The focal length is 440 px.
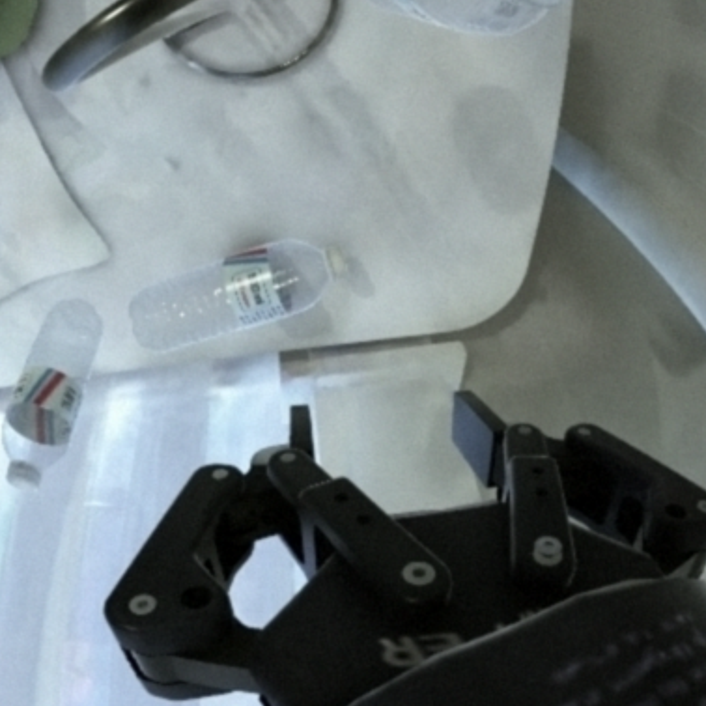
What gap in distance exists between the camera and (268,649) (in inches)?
2.35

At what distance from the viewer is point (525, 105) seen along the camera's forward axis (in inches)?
12.13

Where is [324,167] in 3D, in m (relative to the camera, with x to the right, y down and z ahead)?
(-0.021, -0.148, 0.331)

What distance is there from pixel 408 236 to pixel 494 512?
331 mm

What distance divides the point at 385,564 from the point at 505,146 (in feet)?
1.18

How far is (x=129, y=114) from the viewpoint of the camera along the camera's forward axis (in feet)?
0.88

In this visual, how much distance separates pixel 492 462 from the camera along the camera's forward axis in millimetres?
135

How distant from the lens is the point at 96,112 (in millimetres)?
259

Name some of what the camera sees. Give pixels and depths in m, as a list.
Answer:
- white sheet [42,238]: 0.318 m

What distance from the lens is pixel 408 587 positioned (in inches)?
2.57

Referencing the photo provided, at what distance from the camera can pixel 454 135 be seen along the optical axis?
0.32 metres

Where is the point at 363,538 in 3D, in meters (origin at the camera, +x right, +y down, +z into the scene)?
(0.002, 0.034, 0.078)

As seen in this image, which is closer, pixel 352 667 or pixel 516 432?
pixel 352 667

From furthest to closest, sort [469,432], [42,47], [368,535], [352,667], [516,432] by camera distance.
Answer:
[42,47] → [469,432] → [516,432] → [368,535] → [352,667]

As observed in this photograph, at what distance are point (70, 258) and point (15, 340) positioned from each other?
6.01 inches

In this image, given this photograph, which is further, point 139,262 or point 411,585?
point 139,262

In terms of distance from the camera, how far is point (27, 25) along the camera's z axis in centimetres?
18.5

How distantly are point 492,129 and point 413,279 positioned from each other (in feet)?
0.54
